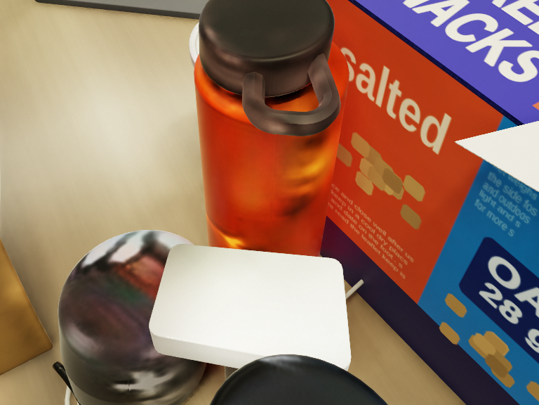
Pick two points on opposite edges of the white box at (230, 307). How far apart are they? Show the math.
Physical span ≈ 10.2 cm
Edge pixels: (155, 300), (347, 319)
Apparent span = √((347 - 155)² + (319 - 300)²) = 193 px
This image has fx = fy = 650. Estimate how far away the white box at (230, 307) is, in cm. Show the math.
Distance from the camera = focal length · physical span / apparent span = 650 · 10.2 / 193 = 34.4 cm
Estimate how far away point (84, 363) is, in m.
0.377
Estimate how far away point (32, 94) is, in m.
0.622
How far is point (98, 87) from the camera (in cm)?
63.0
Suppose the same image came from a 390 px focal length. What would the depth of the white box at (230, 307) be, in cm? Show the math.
Distance from the camera = focal length · physical span / apparent span = 390 · 10.2 / 193 = 20.6 cm
